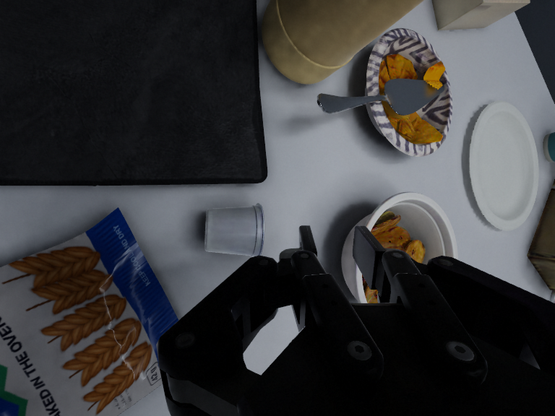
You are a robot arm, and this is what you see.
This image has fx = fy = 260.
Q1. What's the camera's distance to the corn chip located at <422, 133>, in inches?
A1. 13.4 in

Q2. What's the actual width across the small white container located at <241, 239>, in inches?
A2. 1.9 in

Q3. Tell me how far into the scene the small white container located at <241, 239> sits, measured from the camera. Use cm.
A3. 21.3 cm

